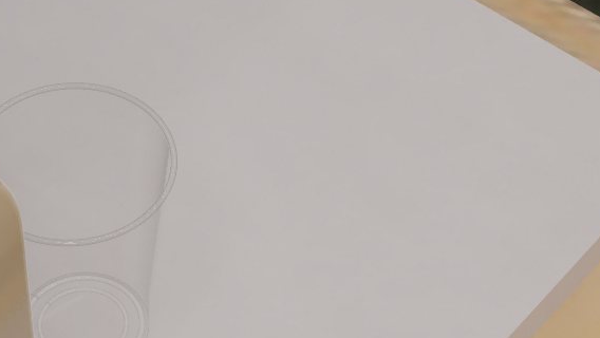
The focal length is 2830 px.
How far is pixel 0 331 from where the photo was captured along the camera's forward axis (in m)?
0.866

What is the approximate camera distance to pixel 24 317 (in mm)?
874

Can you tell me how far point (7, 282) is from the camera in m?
0.854

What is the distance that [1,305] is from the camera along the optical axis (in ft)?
2.815

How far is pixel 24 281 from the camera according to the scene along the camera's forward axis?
0.862 meters
